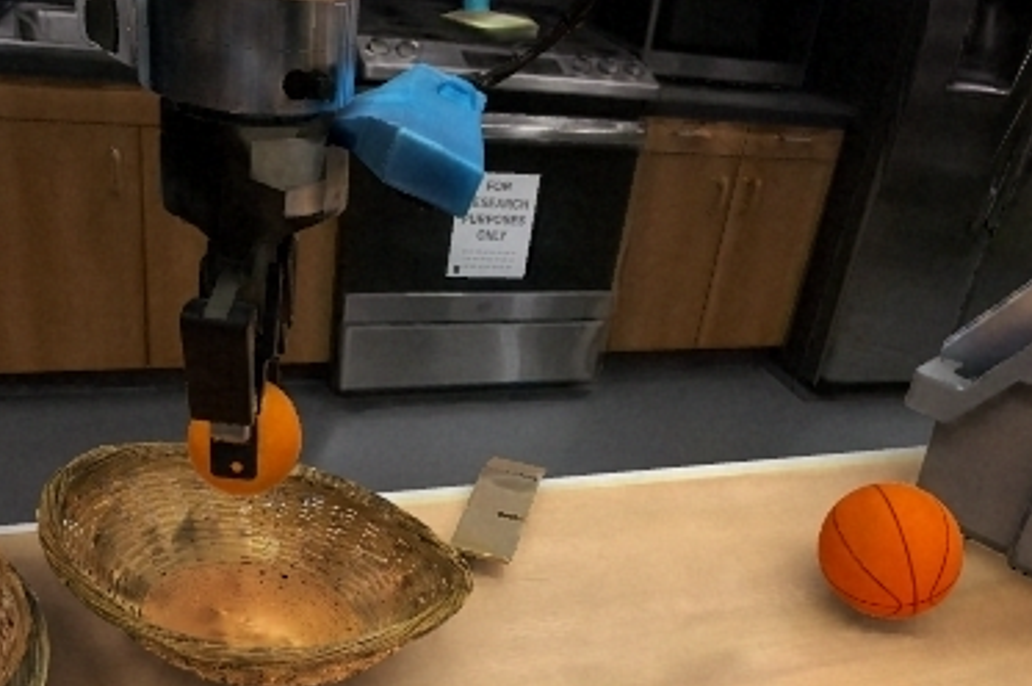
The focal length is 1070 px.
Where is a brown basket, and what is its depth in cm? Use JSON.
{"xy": [217, 615], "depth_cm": 59.8}
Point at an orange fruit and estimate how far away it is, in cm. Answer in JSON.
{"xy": [278, 460], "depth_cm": 51.1}
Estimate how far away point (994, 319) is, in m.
0.724
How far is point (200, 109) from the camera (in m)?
0.423
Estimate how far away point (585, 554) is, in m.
0.706
